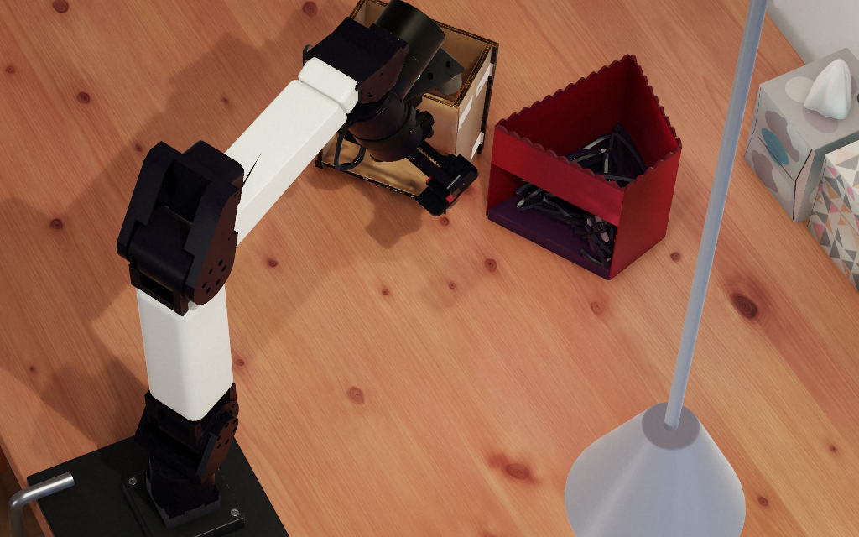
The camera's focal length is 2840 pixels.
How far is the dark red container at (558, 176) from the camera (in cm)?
302.2
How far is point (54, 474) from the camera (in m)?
2.767
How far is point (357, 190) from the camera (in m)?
3.014
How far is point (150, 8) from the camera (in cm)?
315.5
